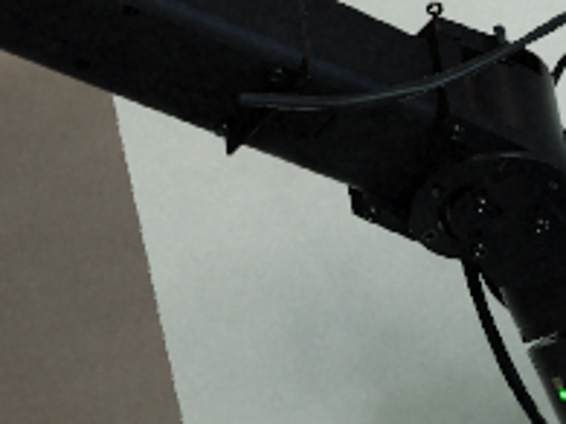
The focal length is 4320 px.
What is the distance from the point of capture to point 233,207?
5.829 ft

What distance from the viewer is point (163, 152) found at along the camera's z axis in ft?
5.903

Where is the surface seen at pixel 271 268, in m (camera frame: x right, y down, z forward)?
(-0.005, 0.023, 1.755)

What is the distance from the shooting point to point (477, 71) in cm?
144.6

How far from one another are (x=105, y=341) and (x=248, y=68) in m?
1.242

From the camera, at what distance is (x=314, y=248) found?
1759mm

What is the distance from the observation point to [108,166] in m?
2.773

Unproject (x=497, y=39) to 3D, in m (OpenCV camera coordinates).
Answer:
(0.075, -0.061, 1.513)

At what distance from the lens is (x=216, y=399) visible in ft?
5.631

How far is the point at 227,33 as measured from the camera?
143.9 centimetres

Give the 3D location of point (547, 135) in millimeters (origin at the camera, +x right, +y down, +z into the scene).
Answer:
(92, -27, 1504)

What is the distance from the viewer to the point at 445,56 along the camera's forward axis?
4.906 ft

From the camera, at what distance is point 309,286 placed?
1.747 m
